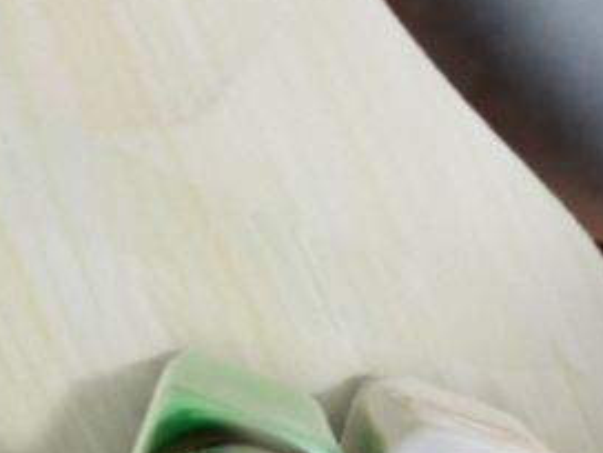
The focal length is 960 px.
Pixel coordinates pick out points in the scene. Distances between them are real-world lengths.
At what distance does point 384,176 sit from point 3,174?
12.3cm

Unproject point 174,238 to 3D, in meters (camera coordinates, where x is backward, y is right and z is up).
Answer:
(-0.308, -0.042, -0.004)

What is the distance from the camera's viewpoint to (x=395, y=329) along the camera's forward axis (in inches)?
12.43

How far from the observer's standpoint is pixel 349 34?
12.49 inches

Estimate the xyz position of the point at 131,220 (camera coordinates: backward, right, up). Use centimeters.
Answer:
(-30.7, -5.5, 0.2)

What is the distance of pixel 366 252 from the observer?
1.035 ft

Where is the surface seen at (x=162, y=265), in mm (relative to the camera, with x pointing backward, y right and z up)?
(-308, -45, -13)

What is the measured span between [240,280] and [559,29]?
5.79 inches

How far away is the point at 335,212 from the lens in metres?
0.315

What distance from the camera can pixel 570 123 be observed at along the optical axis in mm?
382

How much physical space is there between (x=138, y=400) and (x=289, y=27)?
13.0 centimetres

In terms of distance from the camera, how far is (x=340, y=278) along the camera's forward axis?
0.314 meters

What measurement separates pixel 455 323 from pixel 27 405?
14.2cm

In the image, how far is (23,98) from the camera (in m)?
0.304

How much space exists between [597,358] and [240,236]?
0.123 meters

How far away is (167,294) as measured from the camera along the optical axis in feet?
1.008

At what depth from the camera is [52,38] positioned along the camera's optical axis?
306 millimetres
